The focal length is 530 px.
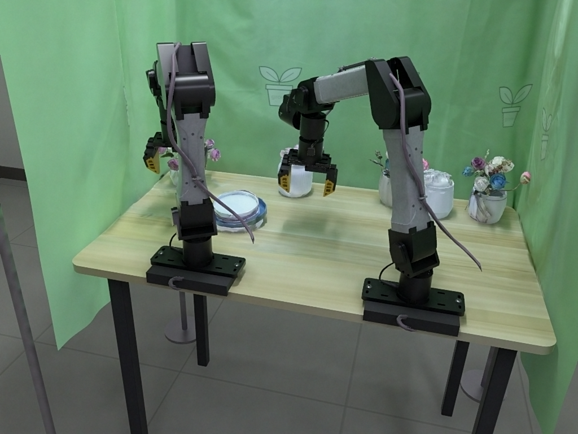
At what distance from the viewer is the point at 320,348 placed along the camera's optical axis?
6.691 ft

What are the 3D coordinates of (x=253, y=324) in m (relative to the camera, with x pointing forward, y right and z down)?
(2.157, -0.147, 0.437)

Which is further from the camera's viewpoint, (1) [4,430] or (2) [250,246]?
(1) [4,430]

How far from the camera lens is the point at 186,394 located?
1.81 meters

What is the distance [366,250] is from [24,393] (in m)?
1.32

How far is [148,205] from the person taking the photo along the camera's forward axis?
56.45 inches

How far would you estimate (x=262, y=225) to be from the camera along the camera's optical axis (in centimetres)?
135.1

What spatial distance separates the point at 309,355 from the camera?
6.573ft

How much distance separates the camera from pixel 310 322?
2.17 m

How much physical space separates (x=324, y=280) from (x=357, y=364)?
0.94m

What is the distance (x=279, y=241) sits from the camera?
1284mm

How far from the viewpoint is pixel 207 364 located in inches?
76.19

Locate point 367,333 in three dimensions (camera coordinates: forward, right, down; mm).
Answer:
(2126, 315, 470)

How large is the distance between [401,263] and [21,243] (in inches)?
89.93

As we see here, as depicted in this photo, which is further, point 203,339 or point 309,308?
point 203,339

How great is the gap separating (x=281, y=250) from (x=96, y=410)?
966 mm

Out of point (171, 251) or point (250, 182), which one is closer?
point (171, 251)

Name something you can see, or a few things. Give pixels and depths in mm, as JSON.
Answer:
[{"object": "white marbled pot", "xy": [482, 205], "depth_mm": 1376}]
